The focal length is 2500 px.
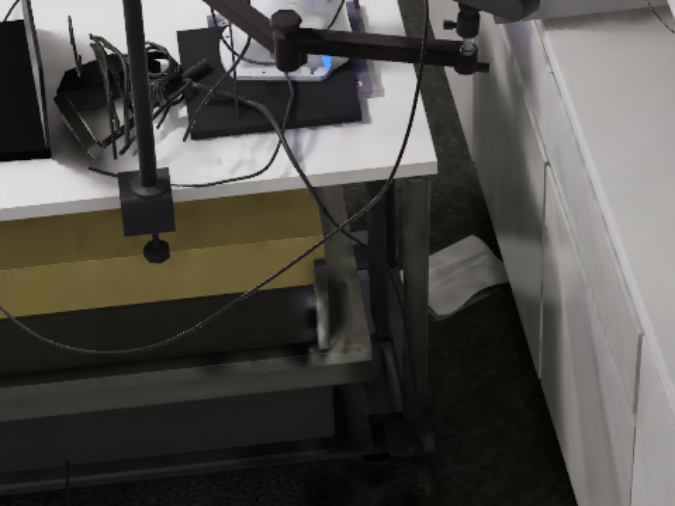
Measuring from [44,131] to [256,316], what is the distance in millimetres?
524

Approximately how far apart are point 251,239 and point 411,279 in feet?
0.94

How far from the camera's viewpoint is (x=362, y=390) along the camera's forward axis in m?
4.49

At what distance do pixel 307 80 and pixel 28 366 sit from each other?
0.68 meters

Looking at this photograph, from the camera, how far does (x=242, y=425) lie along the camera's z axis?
4363mm

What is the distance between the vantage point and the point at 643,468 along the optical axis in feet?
11.82

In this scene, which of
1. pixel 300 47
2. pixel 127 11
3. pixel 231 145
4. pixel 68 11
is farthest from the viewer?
pixel 68 11

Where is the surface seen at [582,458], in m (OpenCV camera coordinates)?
(0.401, 0.337, 4.084)

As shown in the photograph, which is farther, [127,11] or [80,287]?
[80,287]

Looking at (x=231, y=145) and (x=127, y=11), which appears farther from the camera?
(x=231, y=145)

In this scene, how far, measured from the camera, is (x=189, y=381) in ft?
13.99

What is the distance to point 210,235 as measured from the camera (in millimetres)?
4087

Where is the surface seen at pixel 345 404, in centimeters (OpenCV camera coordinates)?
(1.4, 27.1, 447.0)

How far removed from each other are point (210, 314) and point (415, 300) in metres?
0.35

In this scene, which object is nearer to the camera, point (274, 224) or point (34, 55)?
point (34, 55)

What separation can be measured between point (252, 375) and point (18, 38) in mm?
697

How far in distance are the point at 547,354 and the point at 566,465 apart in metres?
0.19

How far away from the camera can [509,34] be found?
13.952 feet

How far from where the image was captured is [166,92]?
4019mm

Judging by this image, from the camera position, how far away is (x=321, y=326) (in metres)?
4.19

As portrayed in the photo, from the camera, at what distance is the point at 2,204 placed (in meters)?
3.87

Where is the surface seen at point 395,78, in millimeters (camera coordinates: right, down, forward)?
(95, -286, 4073)

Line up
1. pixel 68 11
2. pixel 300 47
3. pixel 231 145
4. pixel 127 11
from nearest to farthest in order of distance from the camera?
pixel 300 47 < pixel 127 11 < pixel 231 145 < pixel 68 11
